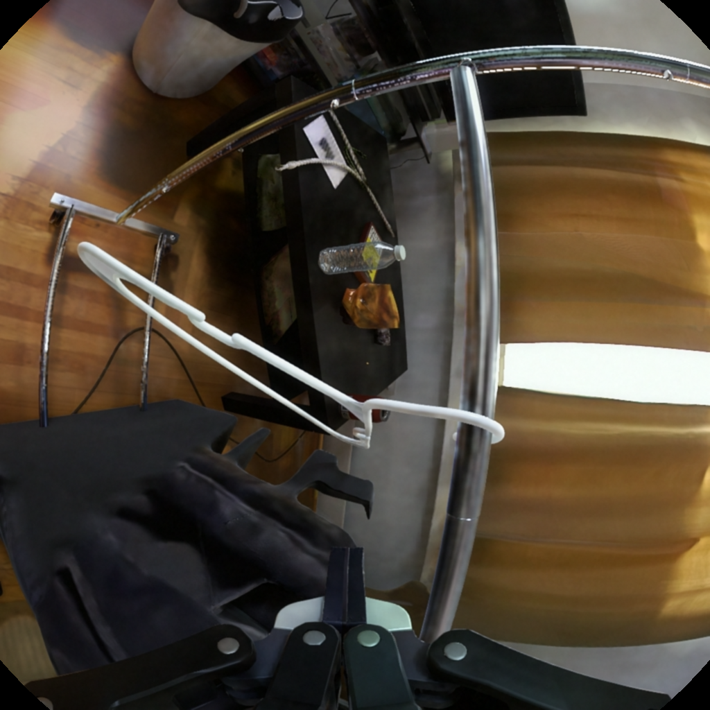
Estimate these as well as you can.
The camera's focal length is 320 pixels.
* **pixel (243, 579) or the white rope at (290, 164) in front:** pixel (243, 579)
* **the clothes hanging rack at (430, 71) range from camera:** 217 millimeters
* **farther object (pixel (285, 438) | the clear water bottle at (353, 261)):** pixel (285, 438)
* **estimated 3D distance, the clear water bottle at (353, 261) to the crumpled golden-brown wrapper at (374, 301):** 145 millimeters
* **the crumpled golden-brown wrapper at (374, 301) depth from viewpoint:** 781 millimeters
* **deeper of the white hangers at (104, 266) and the paper card at (320, 127):** the paper card
* **pixel (87, 146) distance from lens:** 504 millimeters
* **sensor-to-pixel (486, 393) distance:** 187 millimeters
